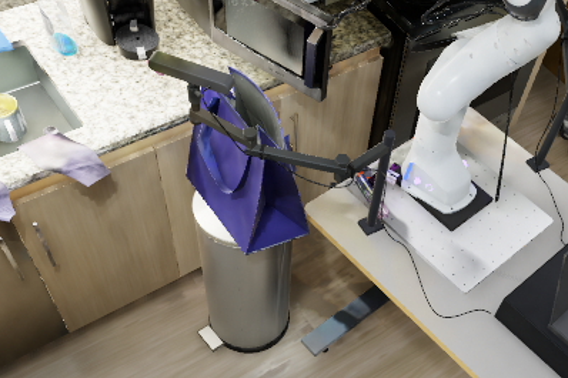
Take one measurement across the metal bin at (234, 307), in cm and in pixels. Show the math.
Real size ≈ 26.9 cm
Edges: (203, 272), (291, 272)
Size in pixels = 291 - 203 = 88 px
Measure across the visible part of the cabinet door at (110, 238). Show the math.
Real size ≈ 39.4 cm
Edges: (37, 268), (166, 216)
Size in pixels = √((166 - 37)² + (268 - 216)²) = 139 px
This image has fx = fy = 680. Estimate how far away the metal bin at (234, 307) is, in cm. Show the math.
Depth = focal length · real size / size in pixels = 680 · 26.9 / 88 = 207.9 cm
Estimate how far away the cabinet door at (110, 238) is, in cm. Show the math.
Depth = focal length · real size / size in pixels = 680 · 39.4 / 139 = 192.7 cm
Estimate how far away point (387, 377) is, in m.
2.411
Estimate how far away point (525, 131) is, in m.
3.208
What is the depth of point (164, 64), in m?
1.344
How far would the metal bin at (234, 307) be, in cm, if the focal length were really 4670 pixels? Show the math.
Depth = focal length · real size / size in pixels = 4670 · 26.9 / 88 = 1427.5 cm
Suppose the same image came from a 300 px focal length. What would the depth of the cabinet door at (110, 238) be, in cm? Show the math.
Depth = focal length · real size / size in pixels = 300 · 39.4 / 139 = 85.0 cm
